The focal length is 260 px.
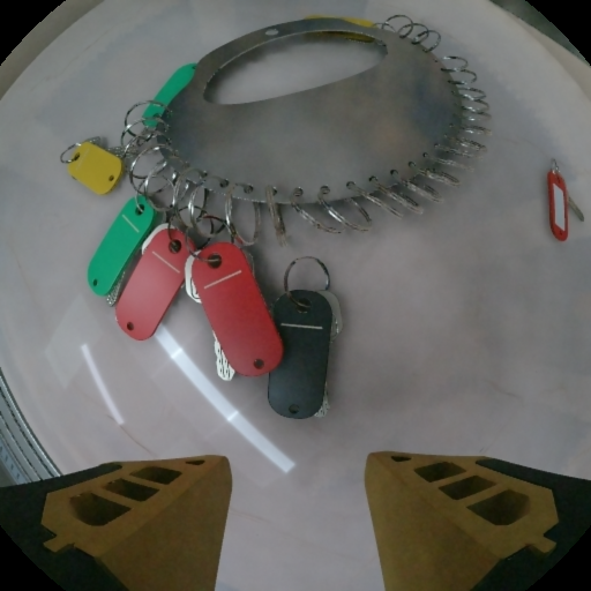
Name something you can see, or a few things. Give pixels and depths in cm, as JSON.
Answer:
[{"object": "red tagged key", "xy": [556, 202], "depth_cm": 9.7}, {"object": "yellow key tag", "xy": [89, 152], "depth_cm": 9.6}, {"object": "red key tag", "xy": [146, 287], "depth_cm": 9.3}, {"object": "green key tag", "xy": [110, 281], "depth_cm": 9.4}, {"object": "black key tag", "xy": [315, 324], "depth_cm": 9.3}, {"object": "grey keyring", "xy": [222, 143], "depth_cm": 9.2}]

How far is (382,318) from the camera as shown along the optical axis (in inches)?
3.93

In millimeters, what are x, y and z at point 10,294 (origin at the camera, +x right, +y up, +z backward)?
(-199, 0, -100)

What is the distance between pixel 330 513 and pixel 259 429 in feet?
0.20

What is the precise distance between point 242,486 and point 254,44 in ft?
0.75

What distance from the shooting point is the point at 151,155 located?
10.3cm

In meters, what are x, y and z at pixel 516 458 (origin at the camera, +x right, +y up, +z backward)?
(0.141, -0.104, -0.097)

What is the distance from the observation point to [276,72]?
0.341 feet

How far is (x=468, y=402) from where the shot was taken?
3.88 inches

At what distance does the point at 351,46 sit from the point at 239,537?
0.30 meters

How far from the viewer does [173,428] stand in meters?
0.10

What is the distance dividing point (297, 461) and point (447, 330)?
0.288 ft

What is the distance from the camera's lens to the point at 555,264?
101mm

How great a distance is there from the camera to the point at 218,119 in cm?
9.2

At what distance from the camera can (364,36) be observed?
98mm
